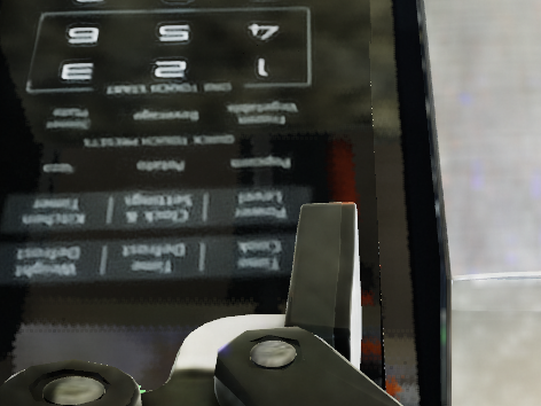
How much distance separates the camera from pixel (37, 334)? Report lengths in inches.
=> 8.8 inches
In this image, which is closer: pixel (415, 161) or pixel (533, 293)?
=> pixel (533, 293)
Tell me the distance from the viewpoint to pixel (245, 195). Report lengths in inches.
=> 9.5 inches
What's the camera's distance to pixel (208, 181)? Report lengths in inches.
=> 9.6 inches
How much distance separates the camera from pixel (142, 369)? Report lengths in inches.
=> 8.5 inches
